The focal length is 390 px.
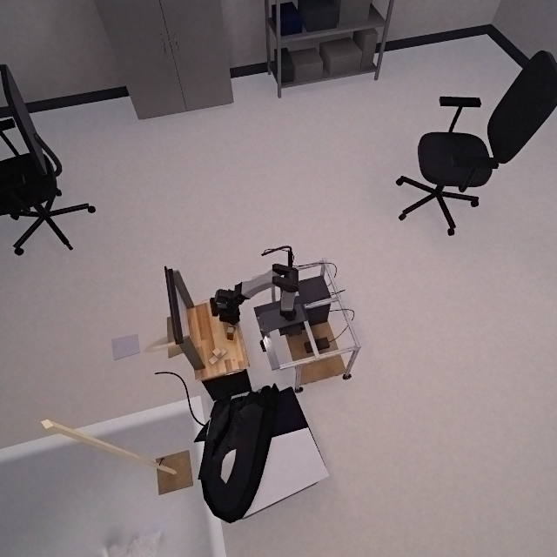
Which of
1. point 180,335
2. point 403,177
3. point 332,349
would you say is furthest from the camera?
point 403,177

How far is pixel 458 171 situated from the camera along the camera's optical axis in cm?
258.0

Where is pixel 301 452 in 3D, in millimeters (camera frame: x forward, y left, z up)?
(1702, -100, -760)

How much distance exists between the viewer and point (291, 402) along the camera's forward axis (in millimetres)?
1818

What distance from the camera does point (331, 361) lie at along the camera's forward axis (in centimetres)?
224.2

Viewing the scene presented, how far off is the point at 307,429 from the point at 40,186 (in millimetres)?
2284

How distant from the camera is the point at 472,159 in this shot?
2328 millimetres

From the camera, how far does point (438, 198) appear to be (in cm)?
294.0

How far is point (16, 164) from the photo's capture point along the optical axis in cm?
269.0

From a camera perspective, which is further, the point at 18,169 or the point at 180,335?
the point at 18,169

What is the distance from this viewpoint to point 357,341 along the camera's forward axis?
190.8cm

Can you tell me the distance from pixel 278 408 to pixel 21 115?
2.135 meters

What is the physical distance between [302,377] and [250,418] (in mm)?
545

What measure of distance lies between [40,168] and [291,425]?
211.8 cm

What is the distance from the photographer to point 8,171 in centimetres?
266.0

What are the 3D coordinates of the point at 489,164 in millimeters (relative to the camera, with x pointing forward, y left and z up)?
(2303, -1243, 669)

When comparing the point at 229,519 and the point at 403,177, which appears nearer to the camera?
the point at 229,519
